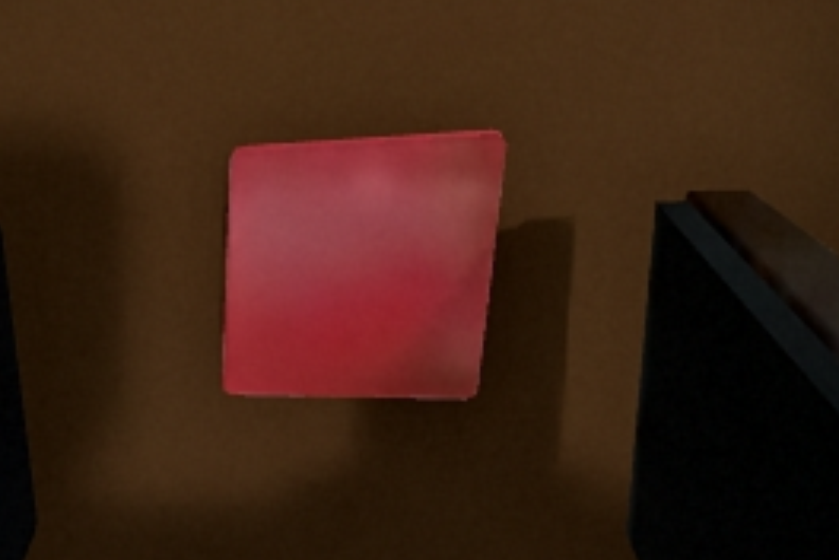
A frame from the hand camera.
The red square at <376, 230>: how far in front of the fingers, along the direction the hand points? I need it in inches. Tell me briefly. Around 0.8in forward.
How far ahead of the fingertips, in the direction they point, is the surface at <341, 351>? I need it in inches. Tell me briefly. Estimated 0.8in.
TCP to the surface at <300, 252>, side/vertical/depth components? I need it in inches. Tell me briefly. 0.1in to the left, 0.0in up and 0.8in forward to get there.
